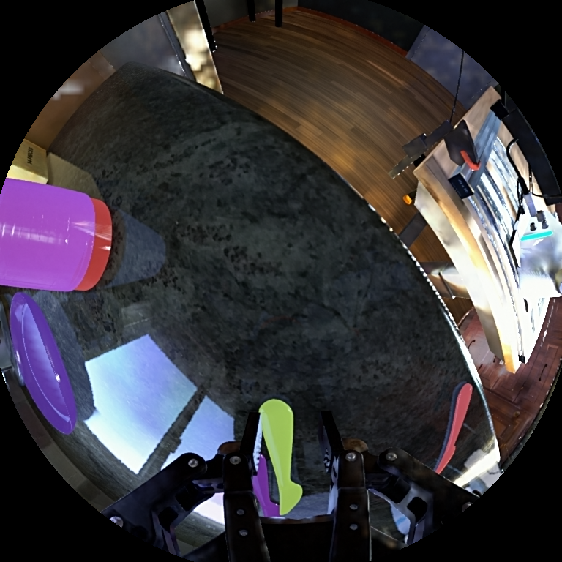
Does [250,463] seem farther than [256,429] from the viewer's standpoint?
No

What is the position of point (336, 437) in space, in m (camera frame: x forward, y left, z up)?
(0.080, -0.029, -0.081)

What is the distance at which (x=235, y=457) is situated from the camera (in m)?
0.064

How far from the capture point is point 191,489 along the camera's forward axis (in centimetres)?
5.3

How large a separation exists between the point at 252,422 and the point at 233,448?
0.022m

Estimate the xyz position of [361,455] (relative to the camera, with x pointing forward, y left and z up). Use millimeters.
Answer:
(62, -36, -79)

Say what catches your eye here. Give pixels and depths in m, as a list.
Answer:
- red plastic knife (460, 410): 0.109 m
- red cup (90, 274): 0.098 m
- green plastic knife (282, 416): 0.105 m

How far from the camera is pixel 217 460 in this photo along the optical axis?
0.066 meters

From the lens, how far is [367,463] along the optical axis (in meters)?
0.061

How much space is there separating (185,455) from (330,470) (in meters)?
0.072

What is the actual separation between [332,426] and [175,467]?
8.3 centimetres

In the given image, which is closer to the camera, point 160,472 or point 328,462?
point 160,472

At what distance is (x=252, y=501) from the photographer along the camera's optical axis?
0.039 meters

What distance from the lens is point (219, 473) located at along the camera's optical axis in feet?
0.188

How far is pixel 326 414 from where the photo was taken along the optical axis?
0.335 feet

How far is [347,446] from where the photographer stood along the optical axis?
0.075m

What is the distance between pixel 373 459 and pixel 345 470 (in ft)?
0.064

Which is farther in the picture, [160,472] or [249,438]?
[249,438]
